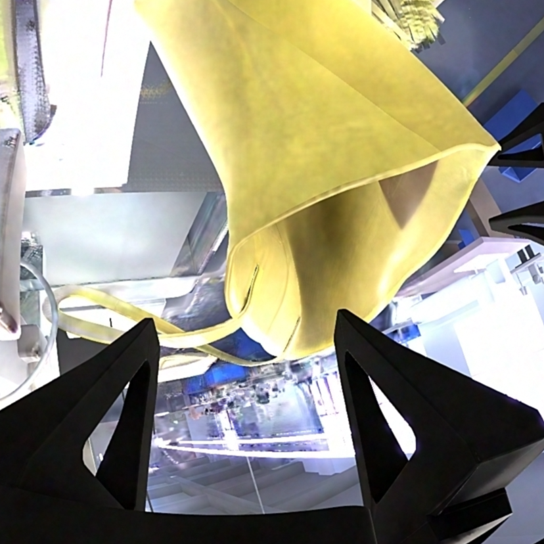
Operator: Between the yellow tote bag at [244, 25] and the tote handle strap at [85, 326], how much farther out is the latter (m)? No need to be exact.
Robot: 0.12 metres
Operator: Please estimate how far the tote handle strap at [85, 326] lies from the spot at pixel [112, 447]. I need it in m. No need to be exact.
Robot: 0.17 metres
Operator: The spot at pixel [347, 202] is how far from the camera (m)? No need to be exact.
Robot: 0.39 metres
